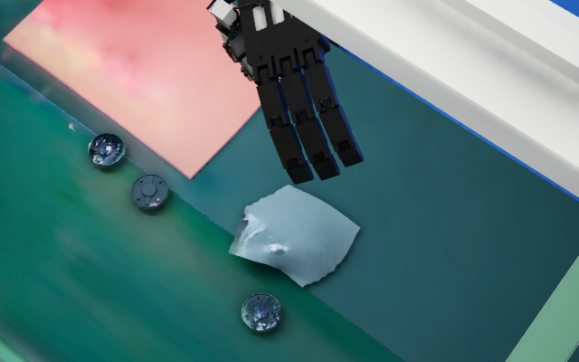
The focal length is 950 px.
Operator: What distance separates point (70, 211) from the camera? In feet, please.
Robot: 5.8
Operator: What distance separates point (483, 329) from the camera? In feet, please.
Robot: 5.4
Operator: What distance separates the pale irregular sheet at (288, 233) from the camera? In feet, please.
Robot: 5.6
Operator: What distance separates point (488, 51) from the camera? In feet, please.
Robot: 2.4
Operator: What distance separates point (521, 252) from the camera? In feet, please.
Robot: 5.6
